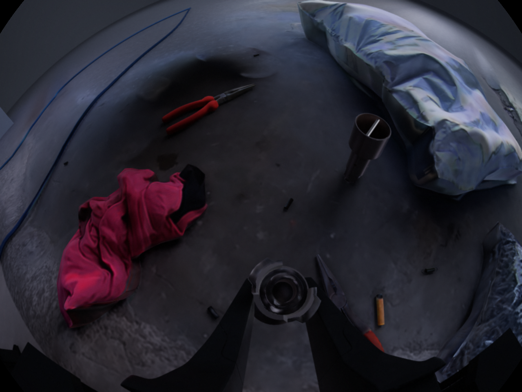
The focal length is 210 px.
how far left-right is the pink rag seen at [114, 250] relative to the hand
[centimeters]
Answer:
19.1cm to the left
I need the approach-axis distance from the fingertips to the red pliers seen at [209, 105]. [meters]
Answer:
around 0.324m
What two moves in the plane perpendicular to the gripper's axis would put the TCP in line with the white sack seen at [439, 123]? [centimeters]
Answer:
21.0cm to the right and 9.0cm up
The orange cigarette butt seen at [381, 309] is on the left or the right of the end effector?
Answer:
right
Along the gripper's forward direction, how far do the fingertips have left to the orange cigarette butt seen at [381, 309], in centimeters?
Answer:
around 3.6cm
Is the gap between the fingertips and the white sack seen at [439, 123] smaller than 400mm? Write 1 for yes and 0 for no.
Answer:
1
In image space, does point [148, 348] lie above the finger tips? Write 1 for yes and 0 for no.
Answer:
0
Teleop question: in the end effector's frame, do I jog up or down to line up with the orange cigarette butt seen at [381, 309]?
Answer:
down
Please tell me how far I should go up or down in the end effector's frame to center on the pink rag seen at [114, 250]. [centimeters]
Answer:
6.6cm down
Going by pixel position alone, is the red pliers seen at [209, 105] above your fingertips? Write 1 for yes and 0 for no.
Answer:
1
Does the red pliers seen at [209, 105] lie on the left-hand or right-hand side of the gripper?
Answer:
left
